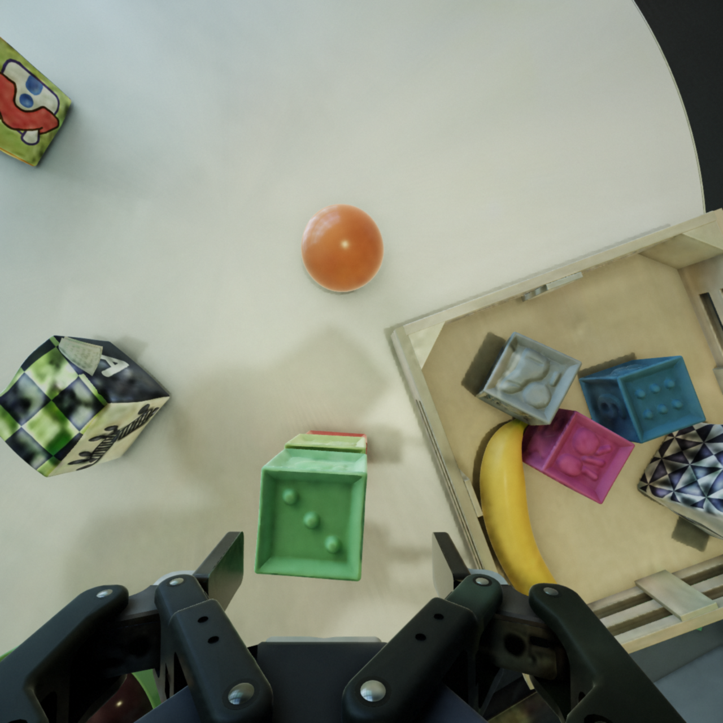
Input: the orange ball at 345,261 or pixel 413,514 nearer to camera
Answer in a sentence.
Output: For the orange ball at 345,261 versus pixel 413,514, closer to the camera is the orange ball at 345,261.
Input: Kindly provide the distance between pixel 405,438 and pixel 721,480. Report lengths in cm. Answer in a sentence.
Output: The 3D distance between pixel 405,438 and pixel 721,480 comes to 23.6cm.
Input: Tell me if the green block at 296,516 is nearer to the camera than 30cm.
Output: yes
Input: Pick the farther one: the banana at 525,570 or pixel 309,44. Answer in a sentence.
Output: Checking the banana at 525,570 against pixel 309,44, the farther from the camera turns out to be pixel 309,44.
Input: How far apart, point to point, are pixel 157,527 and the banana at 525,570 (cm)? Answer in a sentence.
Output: A string stretched from pixel 157,527 to the banana at 525,570 would measure 32.9cm.
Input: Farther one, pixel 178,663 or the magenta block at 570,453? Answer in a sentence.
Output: Out of pixel 178,663 and the magenta block at 570,453, the one further from the camera is the magenta block at 570,453.
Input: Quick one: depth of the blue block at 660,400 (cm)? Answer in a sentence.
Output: The distance between the camera and the blue block at 660,400 comes out to 29.2cm.
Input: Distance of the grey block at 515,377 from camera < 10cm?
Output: no
